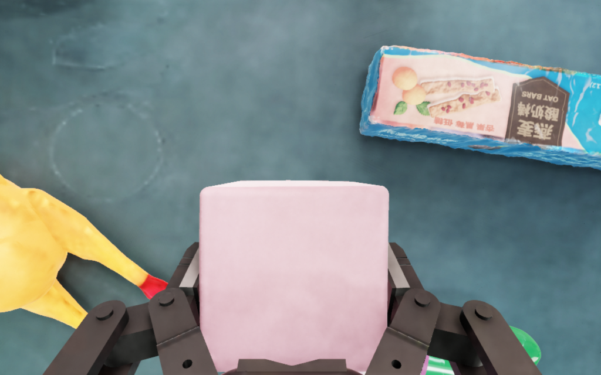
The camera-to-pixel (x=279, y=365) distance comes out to 9.1 cm.
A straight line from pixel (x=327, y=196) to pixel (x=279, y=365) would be 5.6 cm long.
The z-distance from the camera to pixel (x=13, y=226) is 20.2 cm.
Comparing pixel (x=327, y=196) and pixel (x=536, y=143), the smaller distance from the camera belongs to pixel (x=327, y=196).
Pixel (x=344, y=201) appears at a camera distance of 11.6 cm.
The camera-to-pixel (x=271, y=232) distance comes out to 11.6 cm.
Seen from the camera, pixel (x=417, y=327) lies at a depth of 10.0 cm.
